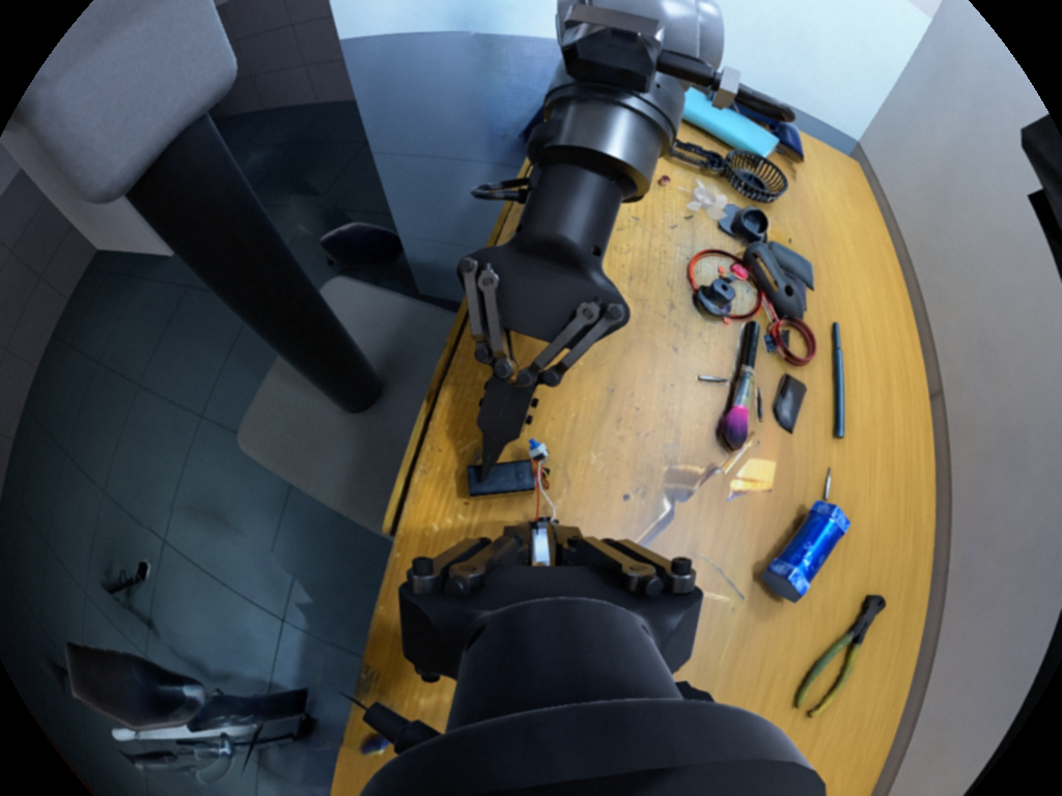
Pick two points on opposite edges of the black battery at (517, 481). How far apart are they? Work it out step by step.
Real size ≈ 4.7 cm
Edges: (468, 486), (547, 479)
Apparent size = √((547 − 468)² + (486 − 479)²) = 79 px
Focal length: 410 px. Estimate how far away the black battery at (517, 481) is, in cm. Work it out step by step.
Depth = focal length × real size ÷ apparent size = 410 × 4.7 ÷ 79 = 24.4 cm
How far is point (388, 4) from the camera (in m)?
0.42
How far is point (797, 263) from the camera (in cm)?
32.3
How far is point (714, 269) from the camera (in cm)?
32.6
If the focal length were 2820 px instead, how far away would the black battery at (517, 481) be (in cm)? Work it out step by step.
Depth = focal length × real size ÷ apparent size = 2820 × 4.7 ÷ 79 = 167.8 cm
